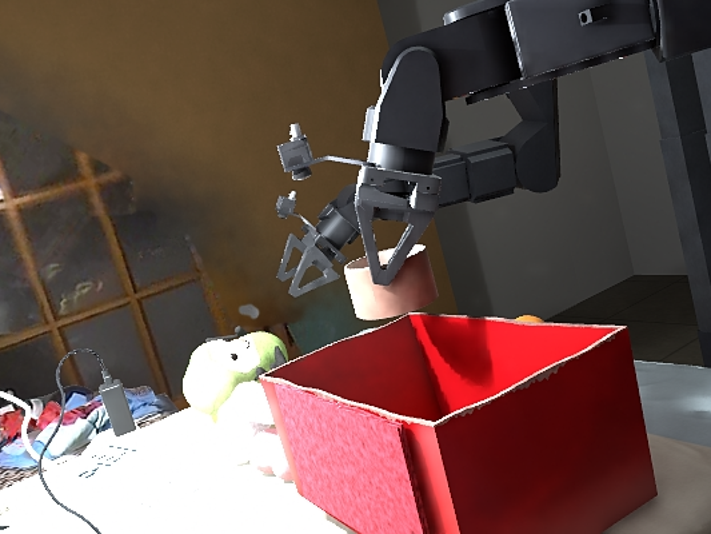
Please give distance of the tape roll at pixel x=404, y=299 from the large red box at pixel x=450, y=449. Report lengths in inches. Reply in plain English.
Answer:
8.7 inches
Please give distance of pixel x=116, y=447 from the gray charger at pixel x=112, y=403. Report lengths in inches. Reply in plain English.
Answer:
2.3 inches
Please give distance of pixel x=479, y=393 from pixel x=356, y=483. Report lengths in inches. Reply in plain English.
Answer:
7.9 inches
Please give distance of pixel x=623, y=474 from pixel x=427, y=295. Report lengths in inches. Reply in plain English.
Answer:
8.8 inches
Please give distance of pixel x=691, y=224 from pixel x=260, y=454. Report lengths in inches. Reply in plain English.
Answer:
30.1 inches
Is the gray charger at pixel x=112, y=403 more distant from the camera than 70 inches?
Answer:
No
